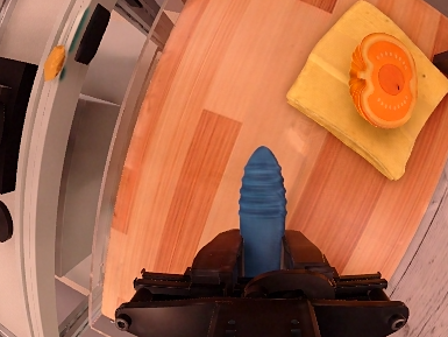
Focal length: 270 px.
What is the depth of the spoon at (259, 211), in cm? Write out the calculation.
Actual span ≈ 2.3 cm
Opposite edges: (238, 211), (287, 211)
Apparent span = 287 − 238 = 49 px
Depth = focal length × actual span ÷ apparent span = 270 × 2.3 ÷ 49 = 12.7 cm
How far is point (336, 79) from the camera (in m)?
0.166
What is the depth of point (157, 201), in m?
0.195
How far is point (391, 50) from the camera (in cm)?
13.5
